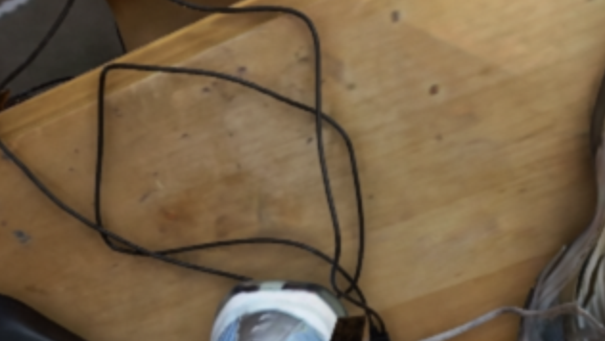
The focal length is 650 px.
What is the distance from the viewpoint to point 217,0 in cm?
70.6

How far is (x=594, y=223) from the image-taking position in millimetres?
323

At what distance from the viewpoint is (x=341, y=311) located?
1.233 feet

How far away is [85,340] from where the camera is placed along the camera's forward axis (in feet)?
1.41
